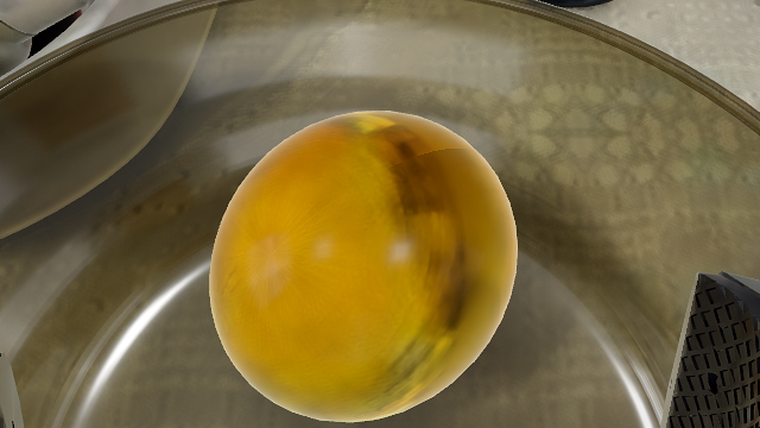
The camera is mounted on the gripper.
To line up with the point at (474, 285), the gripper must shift right.
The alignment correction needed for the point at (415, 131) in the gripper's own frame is 1 centimetre to the right and 3 centimetres up.
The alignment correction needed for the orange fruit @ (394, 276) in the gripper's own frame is 1 centimetre to the right and 1 centimetre up.
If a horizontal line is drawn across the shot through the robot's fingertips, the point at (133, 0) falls above it.
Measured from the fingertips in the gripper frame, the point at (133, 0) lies 7 centimetres to the left, 6 centimetres up and 10 centimetres forward.
